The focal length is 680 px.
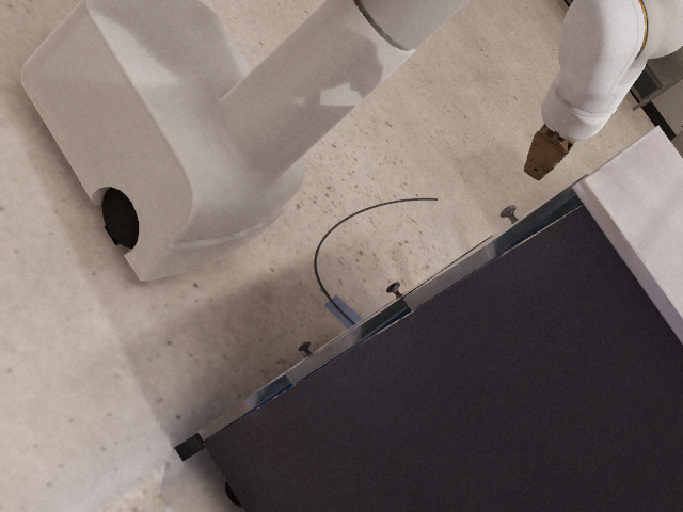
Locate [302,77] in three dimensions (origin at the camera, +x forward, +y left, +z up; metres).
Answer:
(1.103, 0.063, 0.291)

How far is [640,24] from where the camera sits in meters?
0.663

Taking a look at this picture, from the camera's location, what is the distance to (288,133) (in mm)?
1168

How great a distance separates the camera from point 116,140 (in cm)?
121.8

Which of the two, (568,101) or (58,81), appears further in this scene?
(58,81)

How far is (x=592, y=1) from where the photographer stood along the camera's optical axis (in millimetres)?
667

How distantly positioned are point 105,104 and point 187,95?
0.480 feet

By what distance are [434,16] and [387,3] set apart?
2.91 inches

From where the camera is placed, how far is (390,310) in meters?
1.029

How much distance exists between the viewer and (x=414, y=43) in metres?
1.060

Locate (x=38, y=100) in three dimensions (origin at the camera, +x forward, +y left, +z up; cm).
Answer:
(128.8, 57.5, 29.5)

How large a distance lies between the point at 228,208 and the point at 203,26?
1.412 feet

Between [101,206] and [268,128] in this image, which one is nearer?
[268,128]

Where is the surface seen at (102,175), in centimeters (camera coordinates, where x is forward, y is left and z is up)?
(125.3, 44.1, 14.9)

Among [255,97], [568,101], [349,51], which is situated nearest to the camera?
[568,101]

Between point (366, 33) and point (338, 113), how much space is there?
6.38 inches

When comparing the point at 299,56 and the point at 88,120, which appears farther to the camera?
the point at 88,120

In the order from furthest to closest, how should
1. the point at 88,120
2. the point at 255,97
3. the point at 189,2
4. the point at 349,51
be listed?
the point at 189,2, the point at 88,120, the point at 255,97, the point at 349,51

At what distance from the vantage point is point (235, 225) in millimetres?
1303

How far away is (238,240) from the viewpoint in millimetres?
1376

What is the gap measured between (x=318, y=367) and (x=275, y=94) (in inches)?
18.32

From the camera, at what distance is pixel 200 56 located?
52.97 inches

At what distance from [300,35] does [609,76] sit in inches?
21.72
